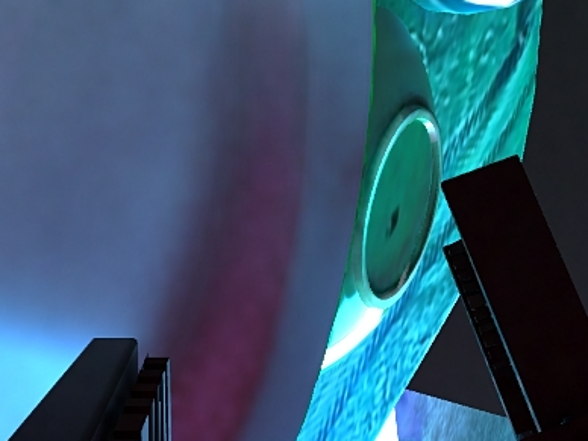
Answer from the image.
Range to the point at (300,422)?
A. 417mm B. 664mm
A.
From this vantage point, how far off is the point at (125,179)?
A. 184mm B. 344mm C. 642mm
B.
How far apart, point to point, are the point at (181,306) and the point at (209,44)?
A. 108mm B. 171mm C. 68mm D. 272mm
C.
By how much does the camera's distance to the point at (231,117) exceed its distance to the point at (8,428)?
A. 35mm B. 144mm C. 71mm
C.
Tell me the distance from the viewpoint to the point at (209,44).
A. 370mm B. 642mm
A.
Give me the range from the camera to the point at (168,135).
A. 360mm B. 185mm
A.
